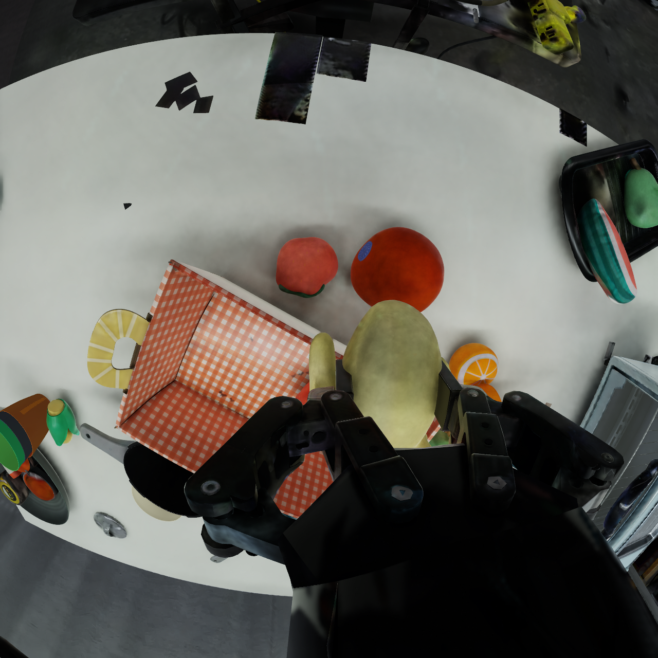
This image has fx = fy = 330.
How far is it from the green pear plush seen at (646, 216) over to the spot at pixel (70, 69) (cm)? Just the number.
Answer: 75.7
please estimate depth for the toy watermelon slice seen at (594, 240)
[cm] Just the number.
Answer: 27.4
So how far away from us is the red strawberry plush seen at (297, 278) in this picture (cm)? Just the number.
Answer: 28.1
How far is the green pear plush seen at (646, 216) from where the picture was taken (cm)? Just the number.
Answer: 26.7
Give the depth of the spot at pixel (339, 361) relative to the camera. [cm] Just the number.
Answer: 16.3
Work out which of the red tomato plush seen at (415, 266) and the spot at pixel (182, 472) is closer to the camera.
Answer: red tomato plush seen at (415, 266)
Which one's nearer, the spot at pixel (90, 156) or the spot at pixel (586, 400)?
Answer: spot at pixel (90, 156)
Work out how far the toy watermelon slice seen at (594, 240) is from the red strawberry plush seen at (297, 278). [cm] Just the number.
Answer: 33.0
